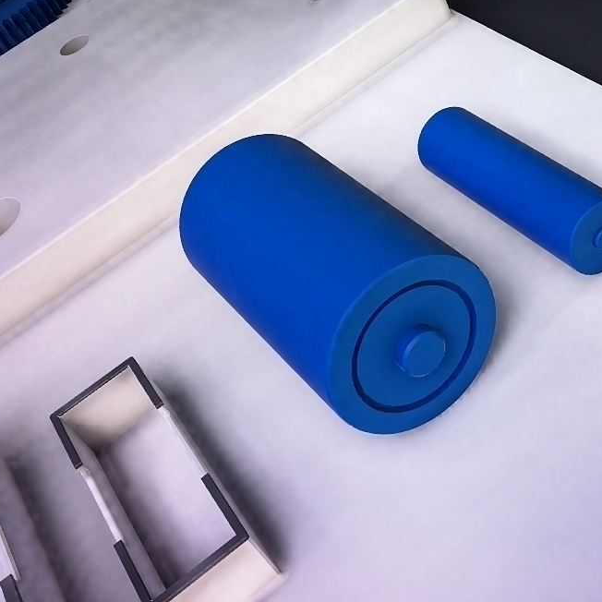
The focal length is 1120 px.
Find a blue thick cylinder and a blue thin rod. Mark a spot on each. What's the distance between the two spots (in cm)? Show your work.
Blue thick cylinder: at (274, 198), depth ≈ 19.3 cm
Blue thin rod: at (508, 169), depth ≈ 20.6 cm
Offset in the image plane ≈ 4.2 cm
Depth offset = 20.6 - 19.3 = 1.3 cm
Total distance = sqrt(offset in the image plane^2 + depth offset^2) = sqrt(4.2^2 + 1.3^2) = 4.4 cm
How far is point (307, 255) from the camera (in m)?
0.180
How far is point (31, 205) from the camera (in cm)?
26.0
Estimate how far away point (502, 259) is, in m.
0.211
